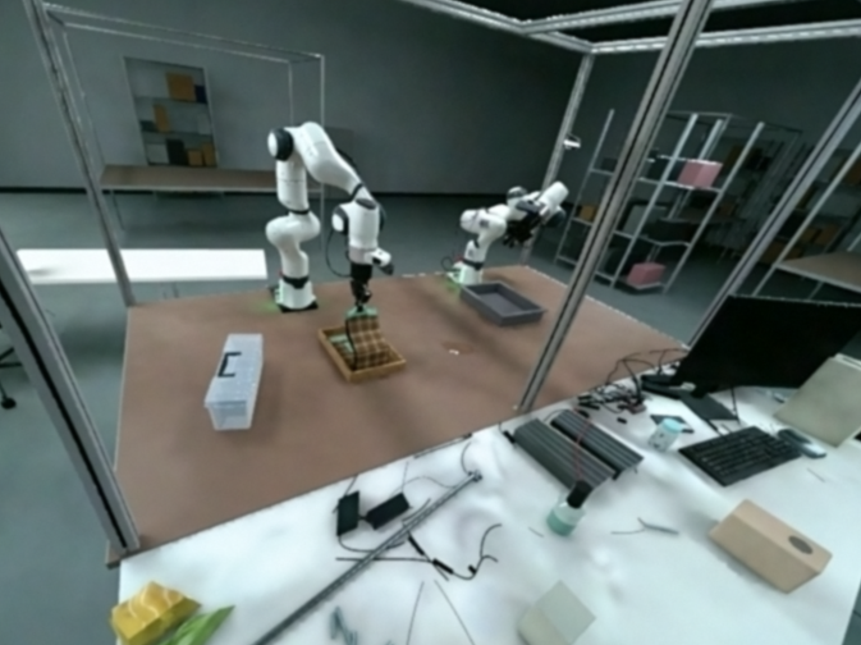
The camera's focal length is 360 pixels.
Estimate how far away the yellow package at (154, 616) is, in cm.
63.5
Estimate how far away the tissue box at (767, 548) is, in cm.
85.7
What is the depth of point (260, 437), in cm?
104.2
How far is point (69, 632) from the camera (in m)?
1.20
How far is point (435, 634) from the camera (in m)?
0.69
